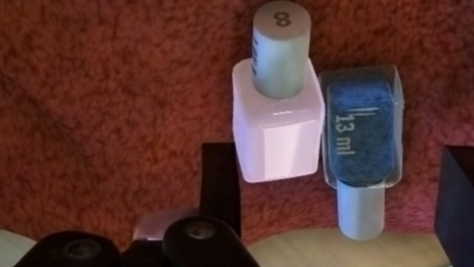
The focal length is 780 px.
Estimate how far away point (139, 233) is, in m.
0.135
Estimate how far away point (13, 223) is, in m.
0.274
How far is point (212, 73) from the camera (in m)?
0.265
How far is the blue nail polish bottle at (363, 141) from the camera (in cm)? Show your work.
True size: about 4.3 cm
Edges: (359, 66), (367, 188)
Size in the image = sqrt((367 - 359)^2 + (188 - 66)^2) = 122 px
Depth = focal length * true size / size in the image = 780 * 4.3 / 122 = 27.5 cm
